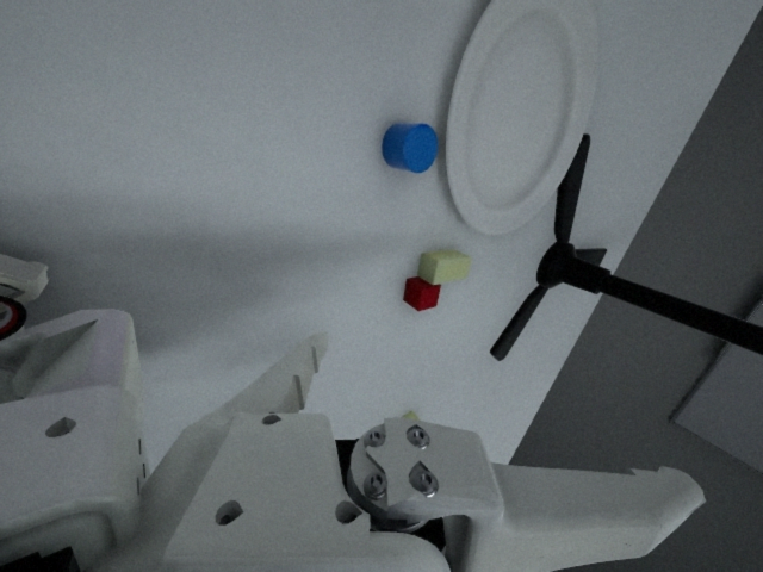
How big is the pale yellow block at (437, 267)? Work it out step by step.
True size ≈ 4.3 cm
Opposite edges: (418, 267), (469, 267)
Size in pixels = 469 - 418 = 51 px
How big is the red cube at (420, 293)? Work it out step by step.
True size ≈ 2.8 cm
Opposite edges: (404, 290), (438, 298)
Size in pixels = sqrt((438 - 404)^2 + (298 - 290)^2) = 35 px
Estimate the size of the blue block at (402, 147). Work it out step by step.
True size ≈ 3.3 cm
Opposite edges: (381, 147), (437, 147)
Size in pixels = 437 - 381 = 56 px
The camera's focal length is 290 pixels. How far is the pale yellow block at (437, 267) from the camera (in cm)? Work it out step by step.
Distance from the camera = focal length * true size / size in pixels = 290 * 4.3 / 51 = 24.5 cm
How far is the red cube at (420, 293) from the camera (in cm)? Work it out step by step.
Distance from the camera = focal length * true size / size in pixels = 290 * 2.8 / 35 = 23.2 cm
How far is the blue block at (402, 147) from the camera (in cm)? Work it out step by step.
Distance from the camera = focal length * true size / size in pixels = 290 * 3.3 / 56 = 17.1 cm
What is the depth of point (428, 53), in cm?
16.7
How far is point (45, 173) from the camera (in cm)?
10.6
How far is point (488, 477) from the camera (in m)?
0.062
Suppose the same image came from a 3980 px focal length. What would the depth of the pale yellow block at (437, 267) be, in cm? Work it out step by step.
Distance from the camera = focal length * true size / size in pixels = 3980 * 4.3 / 51 = 335.6 cm
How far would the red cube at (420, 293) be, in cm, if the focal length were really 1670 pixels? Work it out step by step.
Distance from the camera = focal length * true size / size in pixels = 1670 * 2.8 / 35 = 133.6 cm
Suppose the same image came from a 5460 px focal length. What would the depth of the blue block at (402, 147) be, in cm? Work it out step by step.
Distance from the camera = focal length * true size / size in pixels = 5460 * 3.3 / 56 = 321.8 cm
